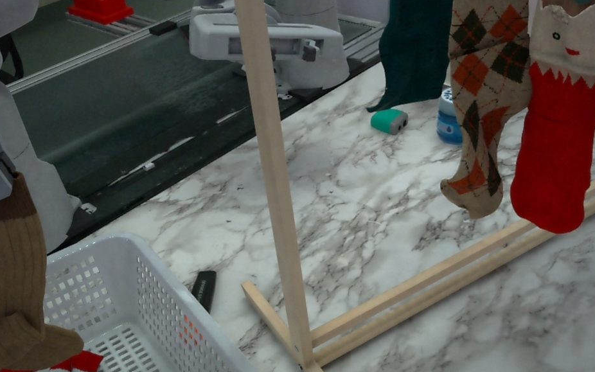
Next, the distance between the argyle sock at <498, 85> and the white plastic basket at <113, 266>. Give it in cm. Return JSON. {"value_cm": 45.5}
I need to know which of the red sock at <552, 207> and the wooden stand at <262, 66> is farther from the camera. Return JSON. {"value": "red sock"}
what depth is the argyle sock at <498, 85> at
Give it in cm. Return JSON. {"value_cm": 59.6}
whether the point at <26, 78> is farther from the viewer than the white plastic basket at <113, 266>
Return JSON. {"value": true}
how about the small teal block at <380, 119>, is it farther than 200 cm from the camera
Return JSON. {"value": false}
What's the camera depth reading for the point at <436, 186> (cm)? Return JSON. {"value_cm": 91.5}
